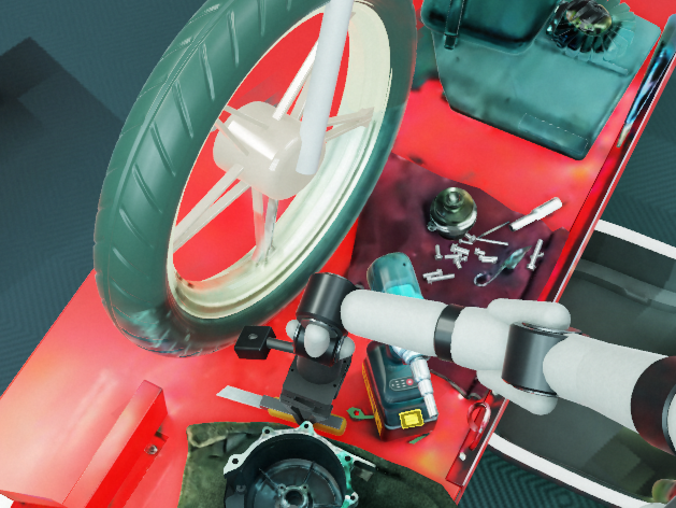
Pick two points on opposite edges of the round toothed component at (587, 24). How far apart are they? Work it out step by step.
Real size ≈ 12.8 cm
Endpoints: (555, 9), (630, 44)
Apparent size = √((630 - 555)² + (44 - 9)²) = 83 px
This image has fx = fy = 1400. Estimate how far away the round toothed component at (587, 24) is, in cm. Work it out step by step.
Distance from the camera = focal length × real size / apparent size = 1400 × 12.8 / 83 = 215.9 cm
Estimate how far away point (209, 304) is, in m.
1.794
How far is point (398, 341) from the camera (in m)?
1.580
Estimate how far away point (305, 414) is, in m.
1.856
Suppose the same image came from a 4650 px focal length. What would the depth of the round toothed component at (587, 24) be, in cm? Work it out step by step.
Distance from the camera = focal length × real size / apparent size = 4650 × 12.8 / 83 = 717.1 cm
